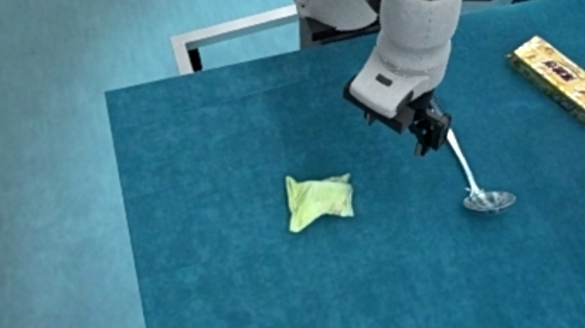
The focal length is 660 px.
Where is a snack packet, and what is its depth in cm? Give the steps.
Location: (558, 71)
Endpoints: (552, 101), (579, 67)
Apparent span = √((579 - 552)² + (101 - 67)²) = 43 px
Physical span ≈ 6.9 cm
Depth = focal length × physical span / apparent span = 660 × 6.9 / 43 = 105.9 cm
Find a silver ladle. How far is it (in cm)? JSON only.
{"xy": [485, 205], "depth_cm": 100.2}
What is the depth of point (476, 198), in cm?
101.2
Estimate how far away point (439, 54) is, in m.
0.791
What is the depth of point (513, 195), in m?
0.975
